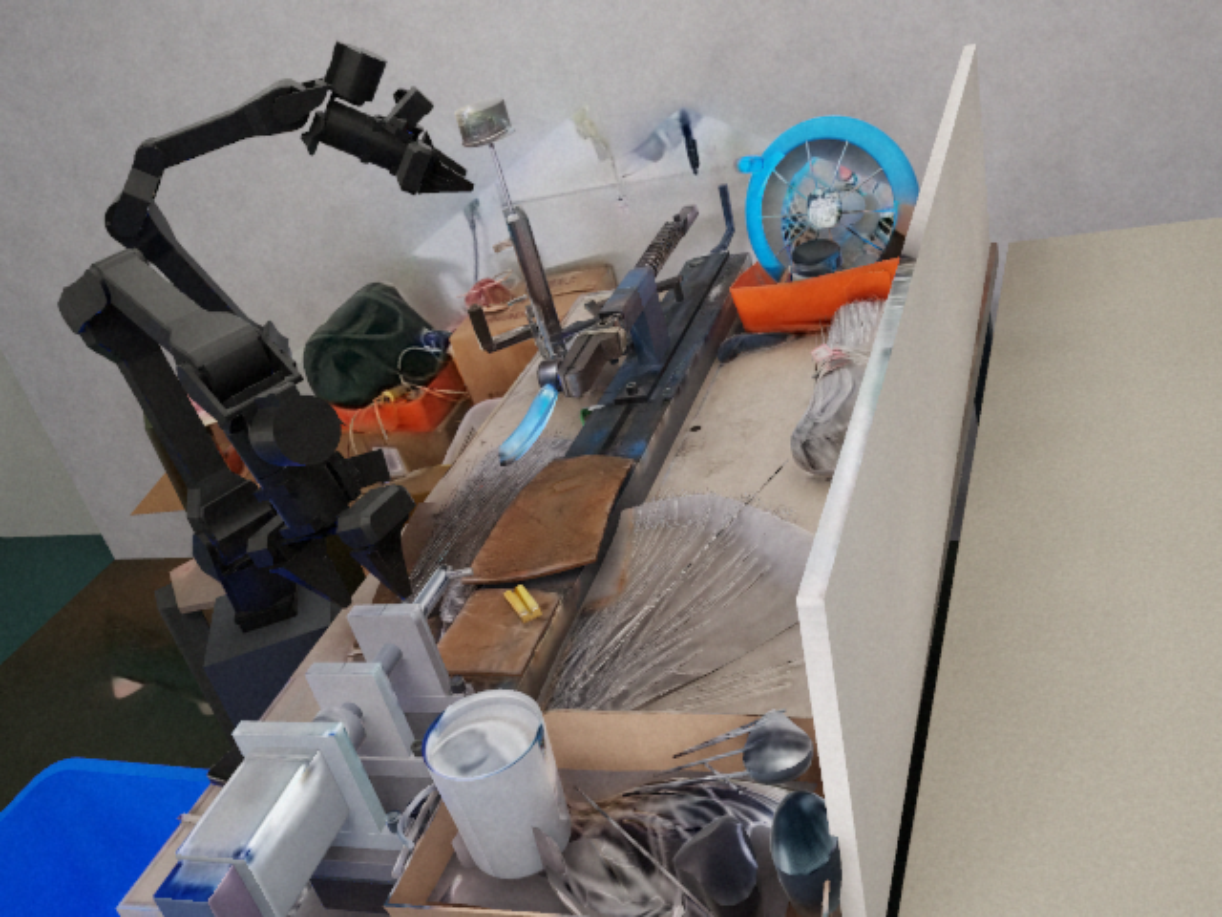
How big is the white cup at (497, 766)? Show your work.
Real size ≈ 11.0 cm
Opposite edges: (464, 699), (536, 844)
Size in pixels = sqrt((536 - 464)^2 + (844 - 699)^2) = 162 px
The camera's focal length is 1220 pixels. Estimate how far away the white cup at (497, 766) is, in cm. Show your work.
Distance from the camera = focal length * real size / size in pixels = 1220 * 11.0 / 162 = 82.8 cm
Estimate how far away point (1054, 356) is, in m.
1.40
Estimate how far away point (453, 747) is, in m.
0.83
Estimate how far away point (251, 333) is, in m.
1.04
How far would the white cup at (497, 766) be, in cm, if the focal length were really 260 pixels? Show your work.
Distance from the camera = focal length * real size / size in pixels = 260 * 11.0 / 162 = 17.7 cm
